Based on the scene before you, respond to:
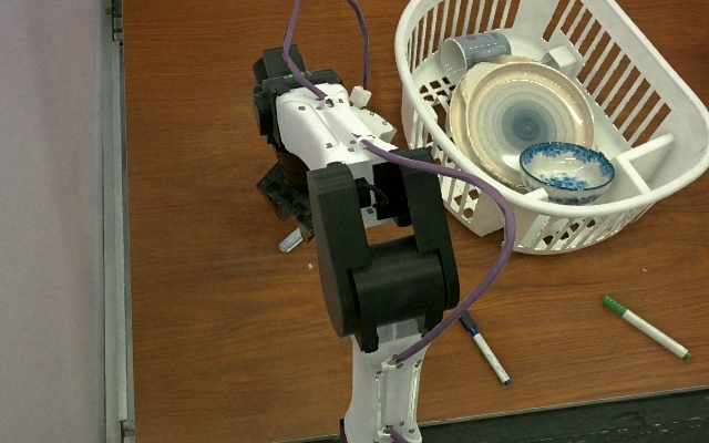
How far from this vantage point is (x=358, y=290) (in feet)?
1.926

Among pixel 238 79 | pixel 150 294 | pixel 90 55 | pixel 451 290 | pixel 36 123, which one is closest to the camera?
pixel 451 290

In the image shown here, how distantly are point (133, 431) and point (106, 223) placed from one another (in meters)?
0.296

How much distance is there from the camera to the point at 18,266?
63.7cm

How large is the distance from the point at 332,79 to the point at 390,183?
0.189 meters

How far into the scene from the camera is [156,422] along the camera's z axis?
3.077 feet

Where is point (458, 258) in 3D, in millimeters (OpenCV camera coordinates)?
(135, 48, 1076)

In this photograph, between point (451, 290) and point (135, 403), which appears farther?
point (135, 403)

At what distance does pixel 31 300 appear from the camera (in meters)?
0.671

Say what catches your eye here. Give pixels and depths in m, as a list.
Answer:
- white basket [685, 163]: 1.038 m
- white pen [483, 343]: 1.009 m

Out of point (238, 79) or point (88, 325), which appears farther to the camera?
point (238, 79)

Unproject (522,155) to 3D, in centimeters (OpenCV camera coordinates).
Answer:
(21.7, -8.5, 106.9)

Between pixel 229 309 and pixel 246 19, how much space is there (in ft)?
1.558

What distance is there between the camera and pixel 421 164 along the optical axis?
1.863 ft

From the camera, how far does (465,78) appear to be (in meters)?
1.120

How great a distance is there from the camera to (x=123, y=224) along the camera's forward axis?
1.087 metres

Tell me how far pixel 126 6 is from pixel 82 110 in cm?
29.5

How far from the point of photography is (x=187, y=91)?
117.2 centimetres
